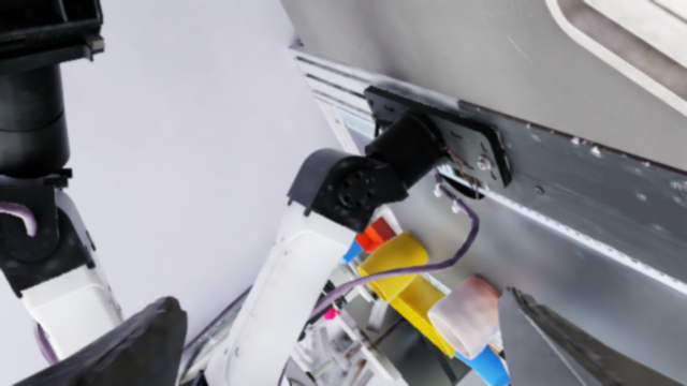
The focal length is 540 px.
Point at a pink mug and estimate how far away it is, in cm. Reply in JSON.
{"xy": [464, 325], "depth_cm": 73.9}
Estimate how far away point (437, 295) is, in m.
1.012
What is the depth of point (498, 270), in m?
0.705
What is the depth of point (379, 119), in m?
0.598
